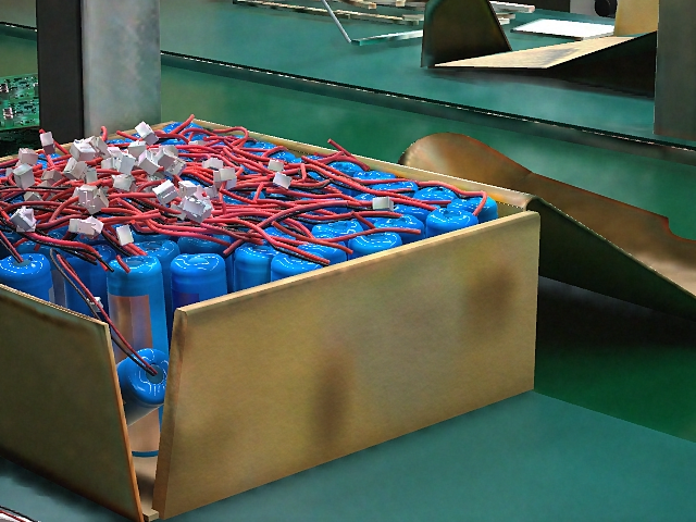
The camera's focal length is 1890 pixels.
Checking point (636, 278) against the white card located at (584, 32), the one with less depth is point (636, 278).
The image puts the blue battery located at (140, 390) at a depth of 57.5 cm.
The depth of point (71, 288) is 62.6 cm.
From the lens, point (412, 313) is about 62.8 cm away.
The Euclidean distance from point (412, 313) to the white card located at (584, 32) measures 97.8 cm.
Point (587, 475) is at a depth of 60.6 cm.
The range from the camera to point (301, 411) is 60.8 cm.
